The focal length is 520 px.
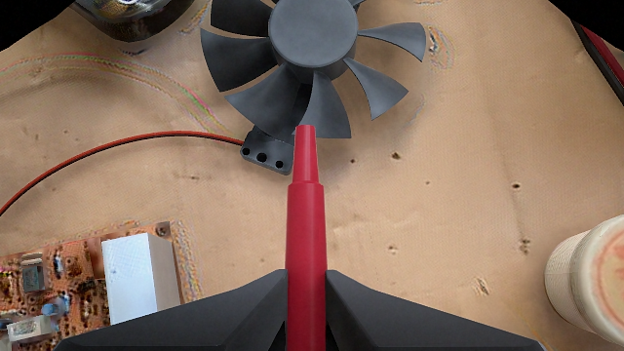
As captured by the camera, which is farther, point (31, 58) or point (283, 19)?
point (31, 58)

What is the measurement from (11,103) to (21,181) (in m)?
0.03

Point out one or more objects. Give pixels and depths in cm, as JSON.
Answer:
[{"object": "dark grey fan", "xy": [303, 32], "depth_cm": 20.0}]

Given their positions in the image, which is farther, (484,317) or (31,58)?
(31,58)

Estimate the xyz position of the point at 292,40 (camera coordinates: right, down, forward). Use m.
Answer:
(-0.007, -0.052, 0.200)

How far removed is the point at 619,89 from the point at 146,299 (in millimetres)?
201

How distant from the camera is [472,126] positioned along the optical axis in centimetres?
21.4

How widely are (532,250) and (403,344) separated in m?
0.17

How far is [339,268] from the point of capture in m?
0.20

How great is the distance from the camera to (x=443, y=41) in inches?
8.72

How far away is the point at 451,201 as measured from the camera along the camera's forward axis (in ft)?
0.68

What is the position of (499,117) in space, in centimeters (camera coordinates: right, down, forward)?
(7.8, -2.4, 21.5)

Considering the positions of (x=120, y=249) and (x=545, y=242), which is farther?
(x=545, y=242)

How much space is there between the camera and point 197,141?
214 mm

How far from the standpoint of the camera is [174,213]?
8.19 inches

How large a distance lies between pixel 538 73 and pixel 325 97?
93mm

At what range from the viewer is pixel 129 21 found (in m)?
0.20

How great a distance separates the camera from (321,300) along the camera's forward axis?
0.411 ft
